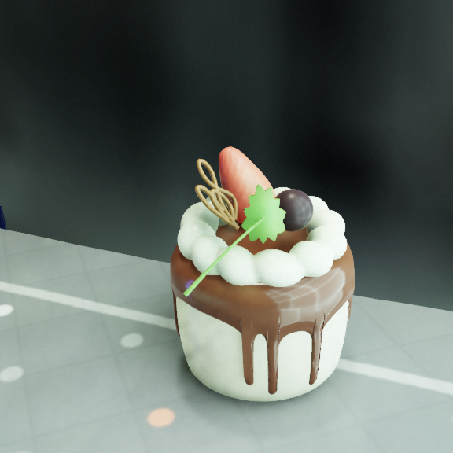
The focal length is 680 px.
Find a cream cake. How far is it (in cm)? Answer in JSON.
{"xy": [251, 248], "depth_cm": 23.5}
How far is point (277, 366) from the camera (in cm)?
22.5
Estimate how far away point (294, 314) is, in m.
0.216
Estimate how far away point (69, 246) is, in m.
0.346
